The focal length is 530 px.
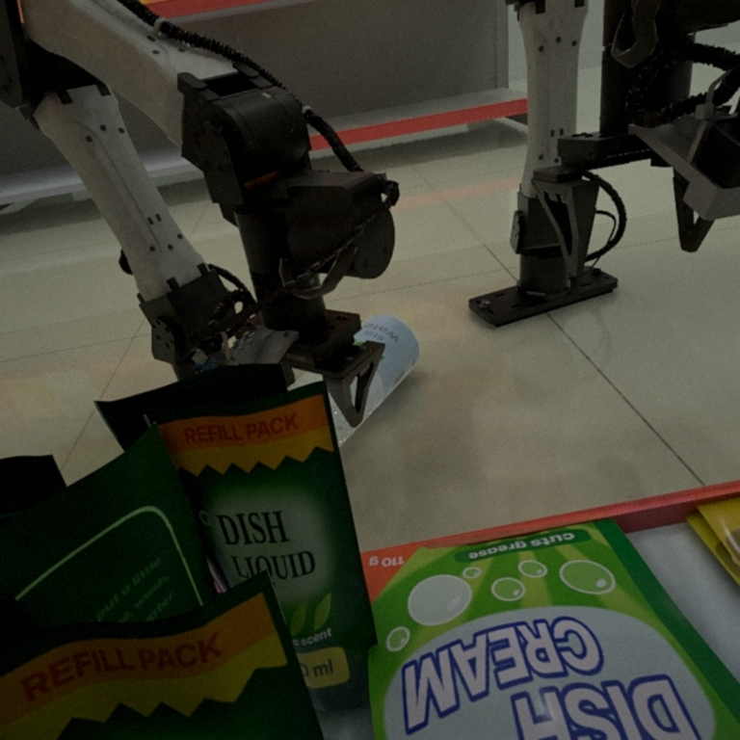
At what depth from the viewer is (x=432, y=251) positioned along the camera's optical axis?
38.07 inches

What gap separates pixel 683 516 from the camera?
28.3 cm

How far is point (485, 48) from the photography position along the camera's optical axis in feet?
6.045

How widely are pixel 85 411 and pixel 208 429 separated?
58.4cm

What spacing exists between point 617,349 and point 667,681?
480 millimetres

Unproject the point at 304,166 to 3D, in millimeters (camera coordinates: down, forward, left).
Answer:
(-163, 427, 52)

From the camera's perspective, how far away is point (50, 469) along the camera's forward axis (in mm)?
165

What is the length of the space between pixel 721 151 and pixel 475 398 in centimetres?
33.0

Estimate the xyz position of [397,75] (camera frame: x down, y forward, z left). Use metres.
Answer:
(-1.024, 1.855, -0.096)

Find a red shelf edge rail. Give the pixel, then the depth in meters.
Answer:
(657, 514), 0.279 meters

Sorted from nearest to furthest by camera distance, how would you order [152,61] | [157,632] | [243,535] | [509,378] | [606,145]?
[157,632], [243,535], [606,145], [152,61], [509,378]

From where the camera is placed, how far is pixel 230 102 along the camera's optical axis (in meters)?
0.364

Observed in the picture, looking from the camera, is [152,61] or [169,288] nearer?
[152,61]

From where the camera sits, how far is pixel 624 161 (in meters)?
0.380

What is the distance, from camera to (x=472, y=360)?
0.644 m

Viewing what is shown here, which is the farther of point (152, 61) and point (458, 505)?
point (458, 505)

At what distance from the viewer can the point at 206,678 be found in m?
0.116

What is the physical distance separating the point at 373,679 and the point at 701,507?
19.1 cm
